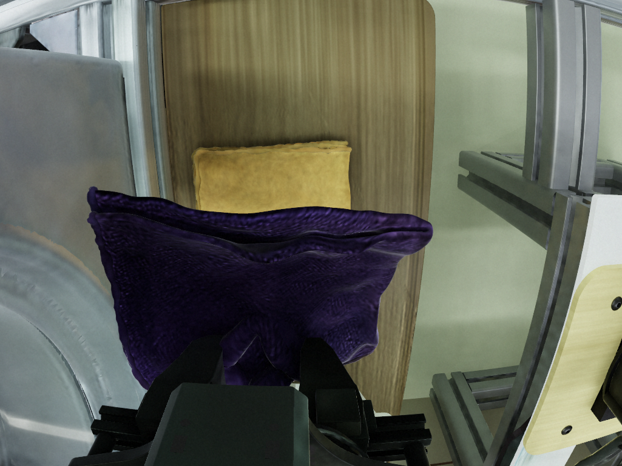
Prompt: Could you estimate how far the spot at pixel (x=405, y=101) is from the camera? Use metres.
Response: approx. 0.238 m

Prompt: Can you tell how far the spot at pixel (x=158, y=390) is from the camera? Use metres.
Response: approx. 0.102 m

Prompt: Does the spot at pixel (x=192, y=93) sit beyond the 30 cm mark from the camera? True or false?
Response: false

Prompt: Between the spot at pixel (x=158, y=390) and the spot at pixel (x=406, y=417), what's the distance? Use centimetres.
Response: approx. 7.2 cm

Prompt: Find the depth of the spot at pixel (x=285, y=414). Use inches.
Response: approx. 2.7 in

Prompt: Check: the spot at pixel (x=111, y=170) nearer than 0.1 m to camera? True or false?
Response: false

